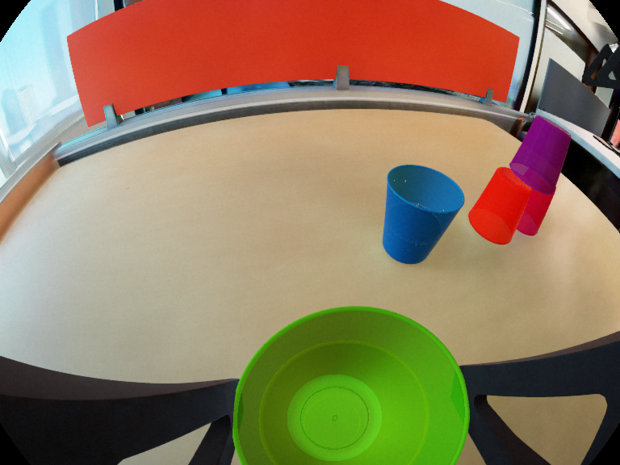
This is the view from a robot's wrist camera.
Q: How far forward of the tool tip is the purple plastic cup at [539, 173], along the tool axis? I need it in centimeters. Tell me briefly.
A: Looks like 12.2 centimeters.
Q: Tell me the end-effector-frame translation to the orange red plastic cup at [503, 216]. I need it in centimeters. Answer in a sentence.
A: Go 22.5 centimeters right, 9.3 centimeters up and 16.7 centimeters forward.
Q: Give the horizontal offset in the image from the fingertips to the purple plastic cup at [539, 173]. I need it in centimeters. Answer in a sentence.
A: I'd say 26.2 centimeters right.
